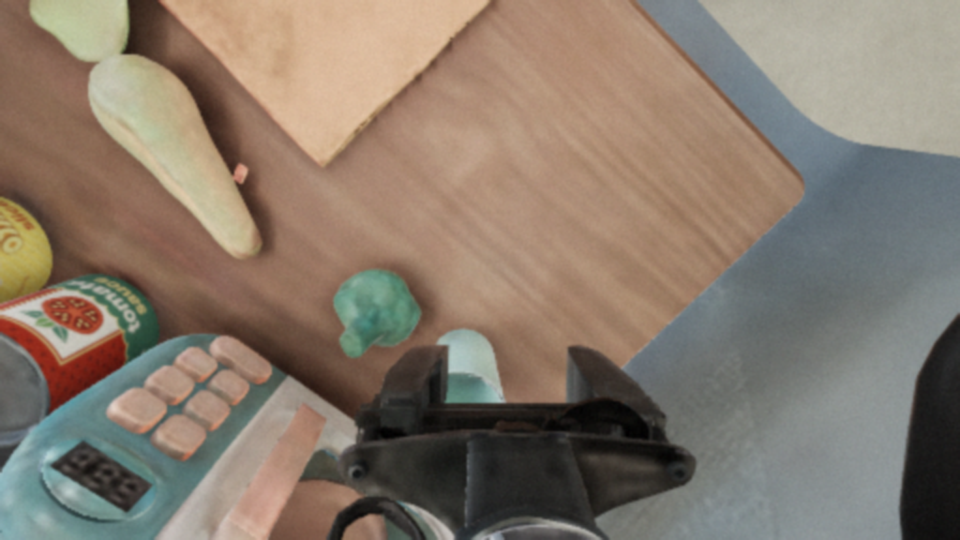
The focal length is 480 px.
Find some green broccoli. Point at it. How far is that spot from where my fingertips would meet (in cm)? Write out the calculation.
Where the fingertips would meet: at (505, 369), depth ≈ 20.3 cm
Green broccoli: at (374, 312), depth ≈ 26.6 cm
Ahead = object depth - fingertip depth = 26.6 - 20.3 = 6.3 cm
Right of the fingertips ≈ -7.0 cm
Down from the fingertips ≈ -1.9 cm
Straight-line distance = √(ahead² + right² + down²) = √(6.3² + (-7.0)² + (-1.9)²) = 9.6 cm
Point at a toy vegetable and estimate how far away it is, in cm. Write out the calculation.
Location: (149, 113)
Opposite edges: (120, 144), (191, 93)
Size in pixels = √((191 - 120)² + (144 - 93)²) = 87 px
Physical size ≈ 4.3 cm
Distance from the camera = focal length × physical size / size in pixels = 480 × 4.3 / 87 = 23.7 cm
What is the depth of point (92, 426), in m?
0.199
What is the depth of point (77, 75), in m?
0.269
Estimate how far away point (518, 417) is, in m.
0.156
